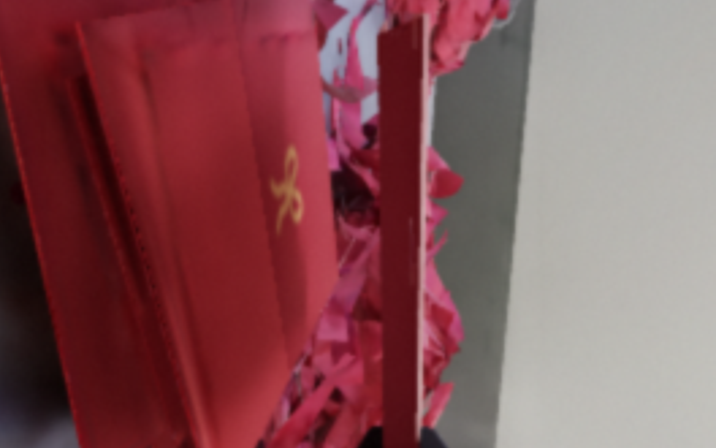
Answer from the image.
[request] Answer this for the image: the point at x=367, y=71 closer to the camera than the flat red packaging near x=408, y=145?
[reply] No.
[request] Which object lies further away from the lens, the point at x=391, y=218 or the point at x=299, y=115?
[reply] The farther one is the point at x=299, y=115.
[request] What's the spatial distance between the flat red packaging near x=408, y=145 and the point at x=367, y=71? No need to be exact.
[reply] Roughly 45 centimeters.
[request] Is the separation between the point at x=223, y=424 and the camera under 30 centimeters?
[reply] Yes.
